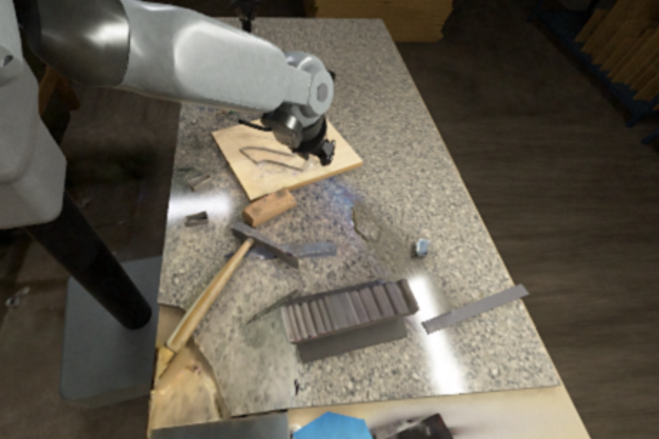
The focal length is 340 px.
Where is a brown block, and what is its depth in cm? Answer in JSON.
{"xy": [276, 199], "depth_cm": 79.4}
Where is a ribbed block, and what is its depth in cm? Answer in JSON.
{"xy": [359, 309], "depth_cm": 60.8}
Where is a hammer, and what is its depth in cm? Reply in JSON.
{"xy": [186, 322], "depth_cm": 63.2}
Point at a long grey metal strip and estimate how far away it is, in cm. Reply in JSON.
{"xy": [428, 325], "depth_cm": 67.5}
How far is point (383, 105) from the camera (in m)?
1.061
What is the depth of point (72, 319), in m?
1.380
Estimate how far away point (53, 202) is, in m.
0.706
